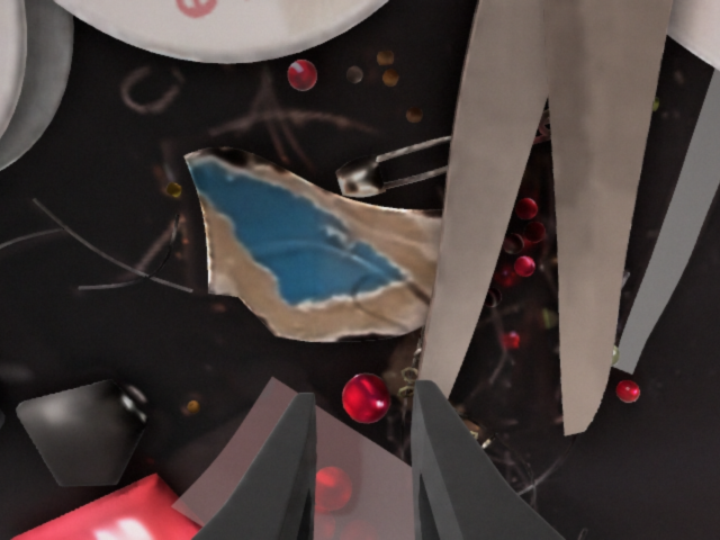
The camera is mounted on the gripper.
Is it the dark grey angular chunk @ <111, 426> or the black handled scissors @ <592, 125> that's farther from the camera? the dark grey angular chunk
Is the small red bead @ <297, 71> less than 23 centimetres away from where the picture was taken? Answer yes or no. yes
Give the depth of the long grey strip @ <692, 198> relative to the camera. 10.6 centimetres
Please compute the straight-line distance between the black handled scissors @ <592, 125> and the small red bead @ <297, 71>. 4.3 centimetres
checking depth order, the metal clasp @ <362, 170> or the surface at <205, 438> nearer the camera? the metal clasp @ <362, 170>
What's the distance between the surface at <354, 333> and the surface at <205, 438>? 4.2 centimetres
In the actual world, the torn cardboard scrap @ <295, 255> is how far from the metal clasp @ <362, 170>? 1.9 centimetres
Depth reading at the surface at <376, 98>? 10.1 centimetres
